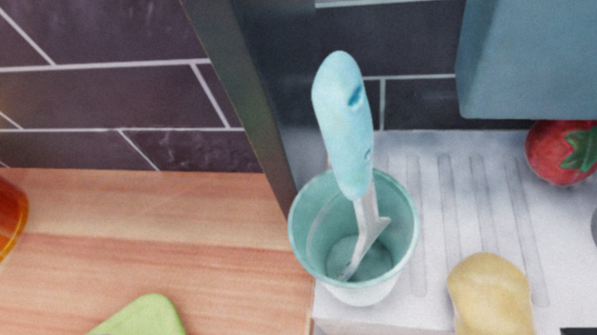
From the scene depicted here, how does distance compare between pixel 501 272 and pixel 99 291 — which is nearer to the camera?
pixel 501 272

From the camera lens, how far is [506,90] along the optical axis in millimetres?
139

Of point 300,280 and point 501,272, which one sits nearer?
point 501,272

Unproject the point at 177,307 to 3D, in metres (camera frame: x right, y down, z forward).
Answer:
(-0.065, 0.075, 0.196)

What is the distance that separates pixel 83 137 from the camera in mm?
220

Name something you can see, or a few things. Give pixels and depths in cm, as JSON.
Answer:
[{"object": "yellow potato", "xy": [479, 293], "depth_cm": 14.4}, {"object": "spatula", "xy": [336, 83], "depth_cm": 7.2}]

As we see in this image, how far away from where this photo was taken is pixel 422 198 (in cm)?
20.2

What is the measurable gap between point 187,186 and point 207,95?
86 millimetres

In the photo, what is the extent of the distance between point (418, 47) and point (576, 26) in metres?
0.071

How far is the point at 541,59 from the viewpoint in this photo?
12.1cm

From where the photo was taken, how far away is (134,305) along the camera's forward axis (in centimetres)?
19.4

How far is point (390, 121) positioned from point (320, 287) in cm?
10.8

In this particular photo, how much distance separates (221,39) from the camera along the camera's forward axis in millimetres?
81

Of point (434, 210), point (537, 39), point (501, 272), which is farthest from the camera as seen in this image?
point (434, 210)

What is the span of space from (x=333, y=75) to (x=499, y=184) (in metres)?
0.167

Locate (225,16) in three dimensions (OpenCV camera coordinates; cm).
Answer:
(-1.5, -3.2, 7.5)

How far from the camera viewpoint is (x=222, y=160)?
222mm

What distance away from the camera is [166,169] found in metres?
0.242
